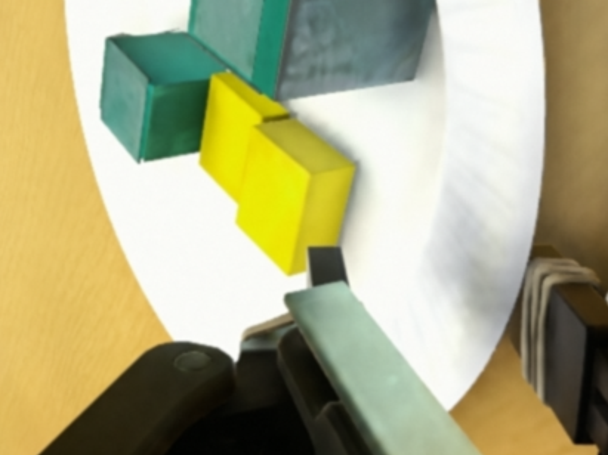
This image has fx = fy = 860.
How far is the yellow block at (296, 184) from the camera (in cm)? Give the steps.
Physical size ≈ 3.9 cm
Edges: (282, 271), (306, 127)
Size in pixels = √((306 − 282)² + (271 − 127)²) = 146 px
Distance from the camera = focal length × physical size / size in pixels = 860 × 3.9 / 146 = 23.0 cm
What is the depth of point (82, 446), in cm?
10.2
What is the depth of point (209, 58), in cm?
26.7
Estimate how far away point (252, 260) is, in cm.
27.3
